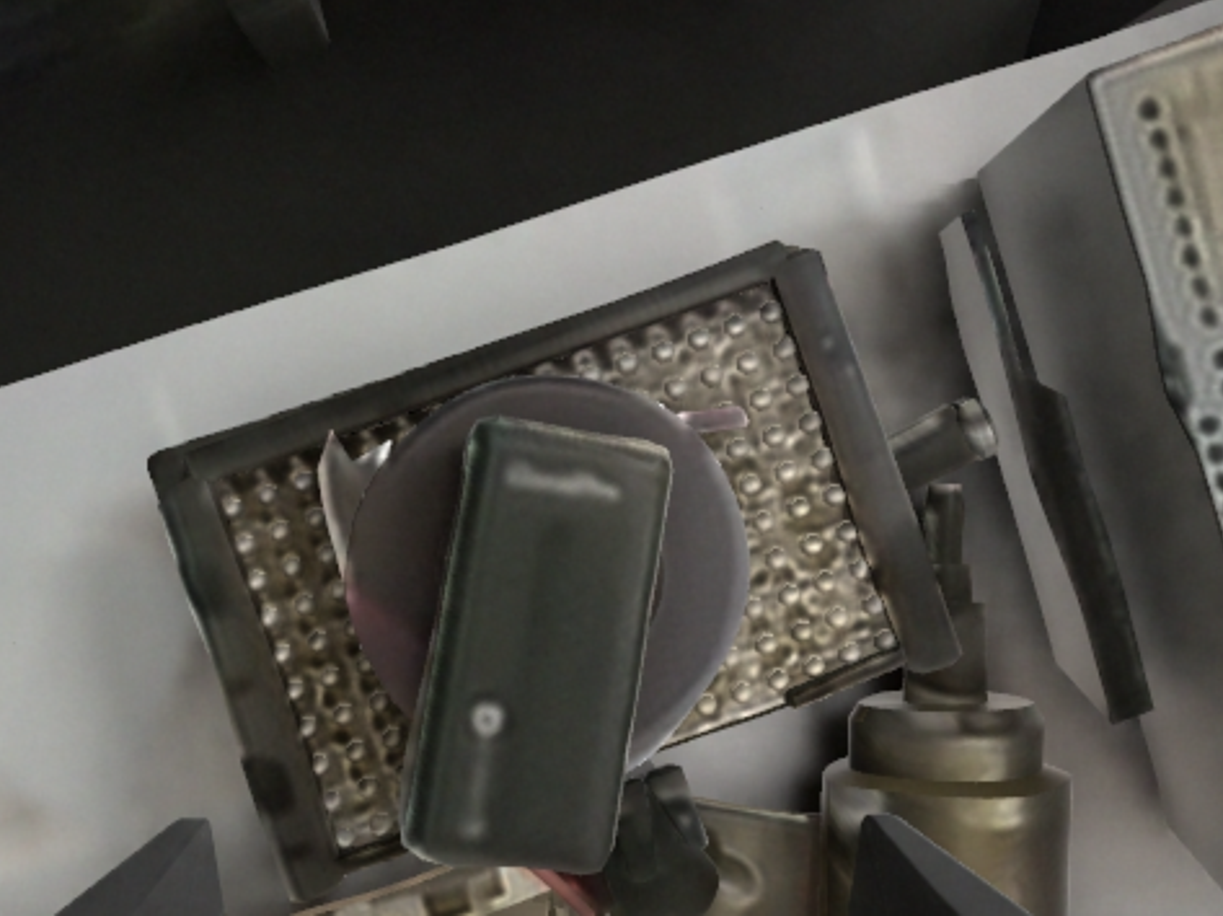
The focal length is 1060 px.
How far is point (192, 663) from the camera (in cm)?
27.5
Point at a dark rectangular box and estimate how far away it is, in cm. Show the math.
Pixel: (544, 586)
Endpoints: (498, 866), (569, 427)
Apparent span = sqrt((569 - 498)**2 + (866 - 427)**2) = 445 px
Physical span ~ 7.4 cm
Depth = focal length * physical span / apparent span = 1060 * 7.4 / 445 = 17.6 cm
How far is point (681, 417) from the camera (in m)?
0.207
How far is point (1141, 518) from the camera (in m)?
0.222
